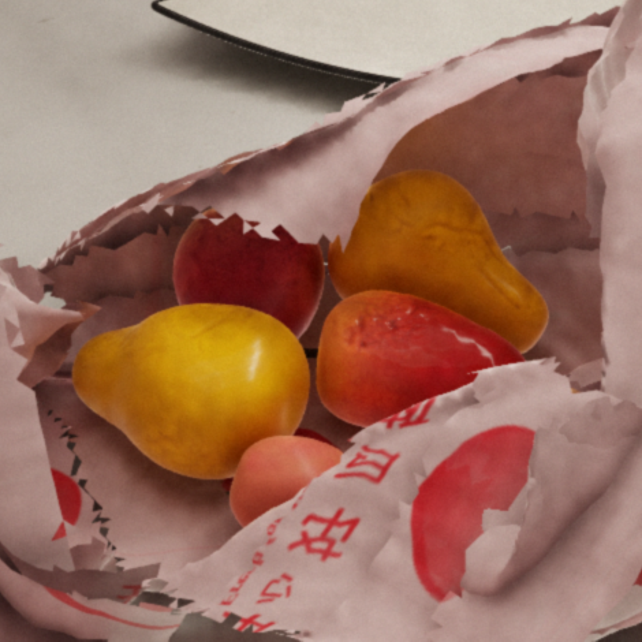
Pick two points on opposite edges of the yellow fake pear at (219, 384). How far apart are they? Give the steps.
Actual span: about 6.7 cm
Edge pixels: (114, 425), (304, 352)
Span in pixels = sqrt((304 - 114)^2 + (425 - 352)^2) = 204 px
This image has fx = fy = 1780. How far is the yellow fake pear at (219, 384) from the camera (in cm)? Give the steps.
Depth = focal length * actual span / span in pixels = 1780 * 6.7 / 204 = 58.5 cm
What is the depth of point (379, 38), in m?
0.880
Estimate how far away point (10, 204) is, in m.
0.768
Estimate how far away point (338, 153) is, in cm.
59.8
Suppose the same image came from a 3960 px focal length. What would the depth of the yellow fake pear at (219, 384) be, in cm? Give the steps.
Depth = focal length * actual span / span in pixels = 3960 * 6.7 / 204 = 130.1 cm
